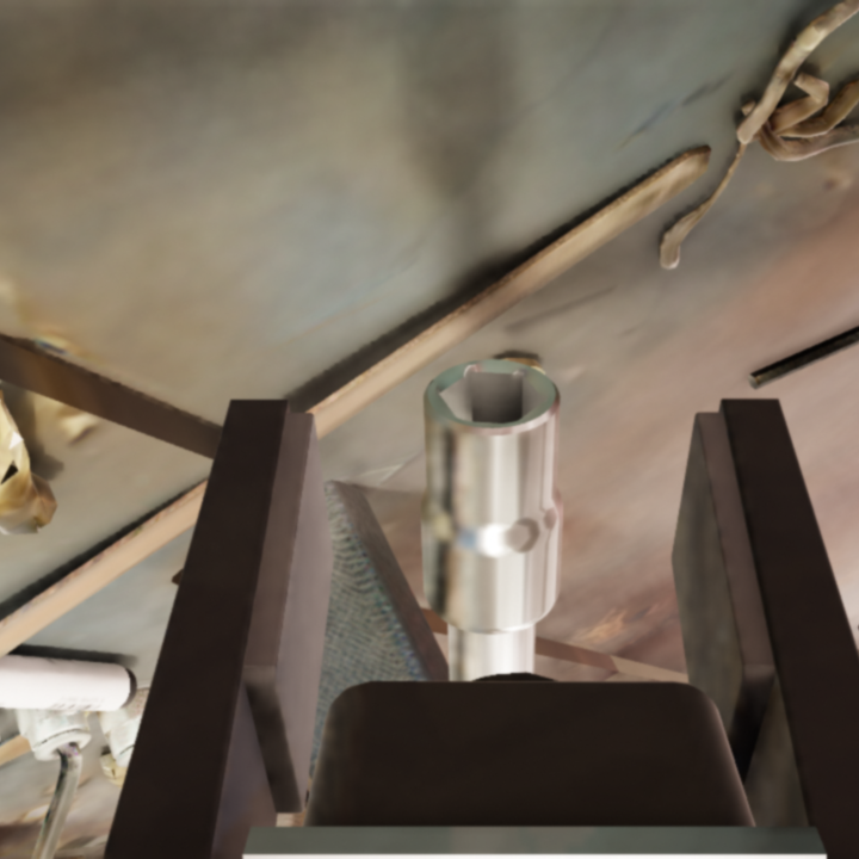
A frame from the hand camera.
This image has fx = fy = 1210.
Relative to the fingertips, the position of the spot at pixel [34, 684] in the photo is lower.
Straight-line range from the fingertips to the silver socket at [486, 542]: 3 cm.
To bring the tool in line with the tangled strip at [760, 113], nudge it right.
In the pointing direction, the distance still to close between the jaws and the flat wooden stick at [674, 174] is 17 cm.
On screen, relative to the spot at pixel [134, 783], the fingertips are higher.
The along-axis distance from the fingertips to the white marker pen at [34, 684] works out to 10 cm.
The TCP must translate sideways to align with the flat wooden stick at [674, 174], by 5 cm right.
